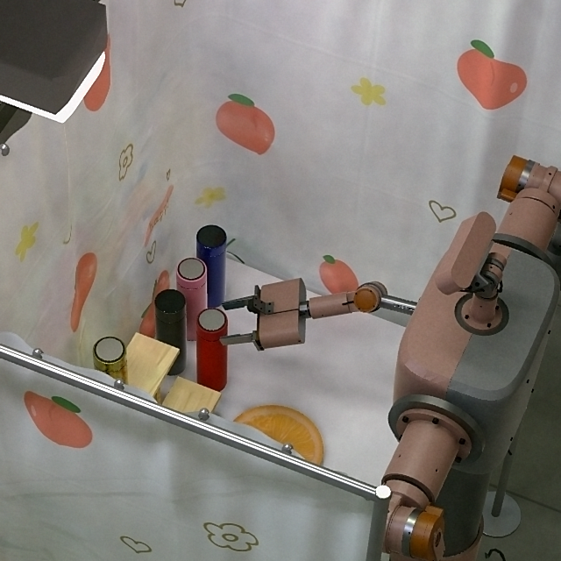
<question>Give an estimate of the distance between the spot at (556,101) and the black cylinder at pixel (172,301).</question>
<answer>Around 0.90 m, point to point.</answer>
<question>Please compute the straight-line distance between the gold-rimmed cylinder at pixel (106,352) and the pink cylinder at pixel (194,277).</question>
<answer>I'd say 0.39 m.</answer>
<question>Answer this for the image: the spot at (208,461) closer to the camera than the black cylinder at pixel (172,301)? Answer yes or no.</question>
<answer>Yes.</answer>
